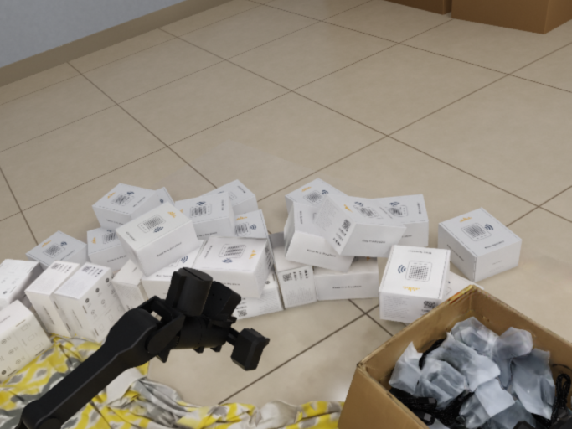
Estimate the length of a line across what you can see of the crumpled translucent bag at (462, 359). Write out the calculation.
Physical size ≈ 10.9 cm
Edge pixels: (443, 342), (487, 382)
Apparent size = √((487 - 443)² + (382 - 342)²) = 59 px
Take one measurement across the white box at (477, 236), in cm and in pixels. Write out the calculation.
Physical size ≈ 18.0 cm
Edge pixels: (468, 212), (491, 275)
Apparent size = √((491 - 468)² + (275 - 212)²) = 67 px
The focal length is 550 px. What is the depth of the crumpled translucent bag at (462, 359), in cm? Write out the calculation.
Distance from the camera = focal length · physical size / apparent size = 550 · 10.9 / 59 = 101.6 cm
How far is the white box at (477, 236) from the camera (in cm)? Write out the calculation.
Distance from the camera = focal length · physical size / apparent size = 550 · 18.0 / 67 = 147.8 cm
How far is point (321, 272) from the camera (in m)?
1.40
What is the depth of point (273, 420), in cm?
114.0
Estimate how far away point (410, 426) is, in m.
0.94
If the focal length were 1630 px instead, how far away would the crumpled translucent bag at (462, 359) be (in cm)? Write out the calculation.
Distance from the camera = focal length · physical size / apparent size = 1630 · 10.9 / 59 = 301.1 cm
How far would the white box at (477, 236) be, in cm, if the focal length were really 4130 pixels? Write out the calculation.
Distance from the camera = focal length · physical size / apparent size = 4130 · 18.0 / 67 = 1109.6 cm
